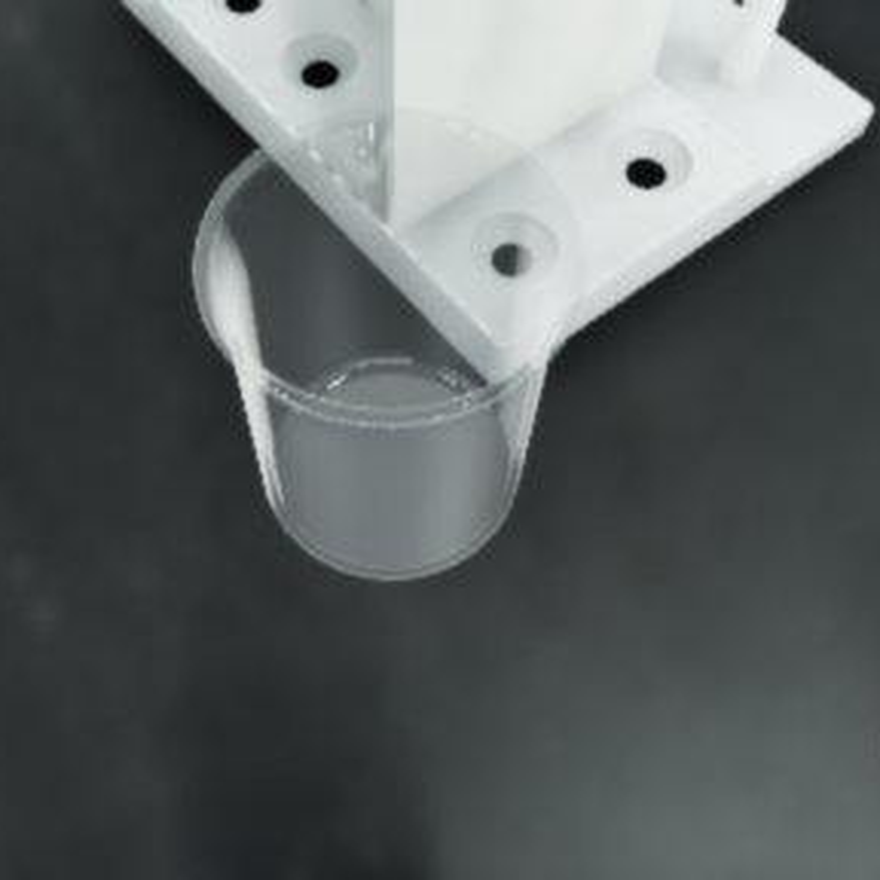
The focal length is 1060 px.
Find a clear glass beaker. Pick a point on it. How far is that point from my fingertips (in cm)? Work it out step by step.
Where the fingertips would meet: pixel (342, 679), depth ≈ 7.1 cm
Clear glass beaker: pixel (401, 426), depth ≈ 11.8 cm
Forward = object depth - fingertip depth = 11.8 - 7.1 = 4.7 cm
Right of the fingertips ≈ 0.5 cm
Down from the fingertips ≈ -1.8 cm
Straight-line distance = √(forward² + right² + down²) = √(4.7² + 0.5² + (-1.8)²) = 5.1 cm
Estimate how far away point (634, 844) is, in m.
0.153
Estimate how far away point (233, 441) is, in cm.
18.5
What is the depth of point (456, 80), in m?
0.170
